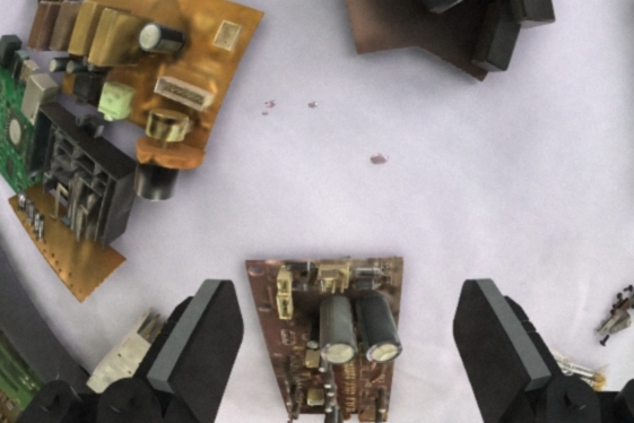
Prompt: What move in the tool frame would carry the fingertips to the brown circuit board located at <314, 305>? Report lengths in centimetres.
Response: left: 1.7, down: 4.7, forward: 5.7

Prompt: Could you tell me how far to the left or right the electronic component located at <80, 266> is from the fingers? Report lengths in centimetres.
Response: left: 14.1

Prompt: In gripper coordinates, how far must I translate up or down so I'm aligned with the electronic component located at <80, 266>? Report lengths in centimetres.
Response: down: 1.1

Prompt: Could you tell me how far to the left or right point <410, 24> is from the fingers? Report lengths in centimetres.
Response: right: 2.4

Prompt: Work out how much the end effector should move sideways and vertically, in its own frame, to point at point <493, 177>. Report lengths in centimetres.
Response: right: 6.7, up: 2.3

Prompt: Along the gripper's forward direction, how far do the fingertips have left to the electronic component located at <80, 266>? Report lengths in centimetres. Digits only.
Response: 3.3

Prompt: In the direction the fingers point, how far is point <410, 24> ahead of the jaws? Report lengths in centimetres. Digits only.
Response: 5.6

